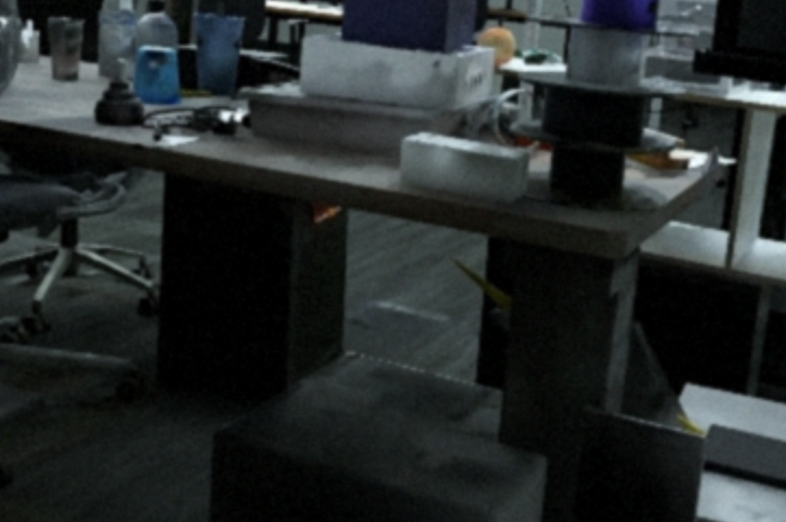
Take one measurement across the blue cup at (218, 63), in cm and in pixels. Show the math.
True span ≈ 13.9 cm
Edges: (218, 15), (218, 95)
Span in the image = 95 - 15 = 80 px
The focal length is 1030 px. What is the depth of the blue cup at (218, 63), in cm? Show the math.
Distance = focal length · true span / span in the image = 1030 · 13.9 / 80 = 179.0 cm
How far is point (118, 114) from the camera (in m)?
1.414
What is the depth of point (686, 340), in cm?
186.8
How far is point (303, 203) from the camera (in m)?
2.351
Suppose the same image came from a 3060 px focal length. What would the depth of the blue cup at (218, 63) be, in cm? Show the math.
Distance = focal length · true span / span in the image = 3060 · 13.9 / 80 = 531.7 cm
